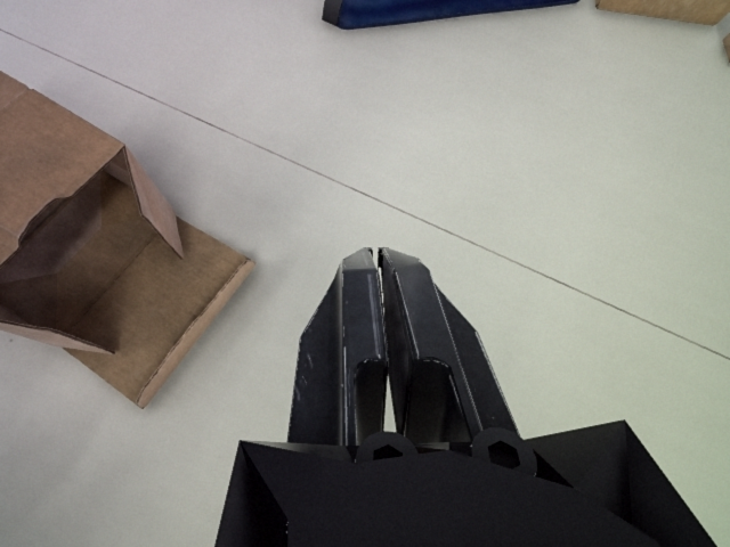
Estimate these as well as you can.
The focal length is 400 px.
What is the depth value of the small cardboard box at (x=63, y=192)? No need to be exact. 7 in.
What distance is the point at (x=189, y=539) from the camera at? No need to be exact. 8 in.
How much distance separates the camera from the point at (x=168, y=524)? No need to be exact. 8 in.
